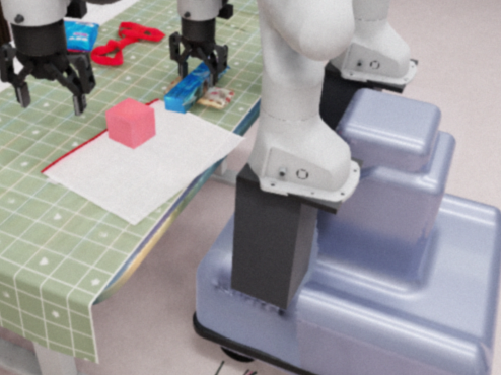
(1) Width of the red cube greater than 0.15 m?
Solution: No.
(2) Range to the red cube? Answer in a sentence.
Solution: That's 1.21 m.
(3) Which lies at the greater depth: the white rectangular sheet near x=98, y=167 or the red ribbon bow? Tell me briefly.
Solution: Looks like the red ribbon bow.
